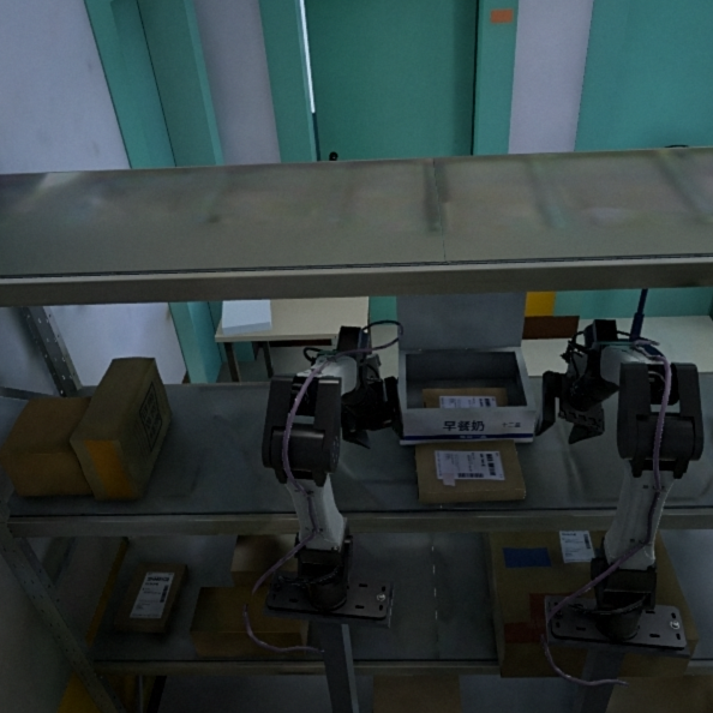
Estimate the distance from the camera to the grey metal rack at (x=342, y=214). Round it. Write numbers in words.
One hundred nine centimetres.
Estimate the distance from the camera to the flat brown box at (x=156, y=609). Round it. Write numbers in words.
One hundred seventy-four centimetres.
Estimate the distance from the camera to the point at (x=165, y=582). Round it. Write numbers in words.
One hundred eighty centimetres.
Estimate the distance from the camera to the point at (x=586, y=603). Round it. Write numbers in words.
One hundred nine centimetres.
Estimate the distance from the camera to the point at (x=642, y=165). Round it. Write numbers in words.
One hundred seventeen centimetres.
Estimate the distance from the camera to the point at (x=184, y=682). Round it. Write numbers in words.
Two hundred twenty centimetres.
